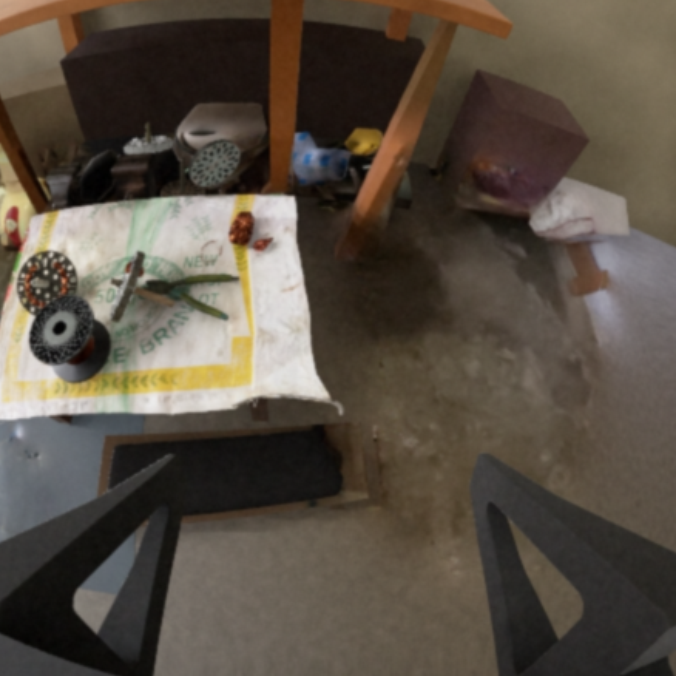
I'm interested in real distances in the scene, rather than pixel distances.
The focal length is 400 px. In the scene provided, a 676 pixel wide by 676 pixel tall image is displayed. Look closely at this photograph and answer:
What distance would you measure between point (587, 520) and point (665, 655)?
0.034 metres

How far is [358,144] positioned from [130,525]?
104.5cm

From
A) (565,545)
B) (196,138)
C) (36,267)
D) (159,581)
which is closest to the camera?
(565,545)

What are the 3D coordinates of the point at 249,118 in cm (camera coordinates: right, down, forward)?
(-22.3, -57.3, 90.8)

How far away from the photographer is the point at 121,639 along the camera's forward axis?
0.229 ft

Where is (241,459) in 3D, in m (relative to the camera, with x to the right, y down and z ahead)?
(-0.193, 0.239, 0.751)

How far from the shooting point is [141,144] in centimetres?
81.5

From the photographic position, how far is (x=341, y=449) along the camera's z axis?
2.651ft

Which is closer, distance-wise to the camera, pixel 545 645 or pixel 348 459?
pixel 545 645

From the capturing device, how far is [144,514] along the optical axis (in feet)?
0.271

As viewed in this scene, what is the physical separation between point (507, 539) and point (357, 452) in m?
0.744

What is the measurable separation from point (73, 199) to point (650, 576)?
106.2 cm

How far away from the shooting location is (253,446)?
2.519ft

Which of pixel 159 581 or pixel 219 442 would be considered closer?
pixel 159 581

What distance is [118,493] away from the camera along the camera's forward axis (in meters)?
0.077

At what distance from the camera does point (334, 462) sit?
2.583ft

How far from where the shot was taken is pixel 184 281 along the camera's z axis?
0.666 metres
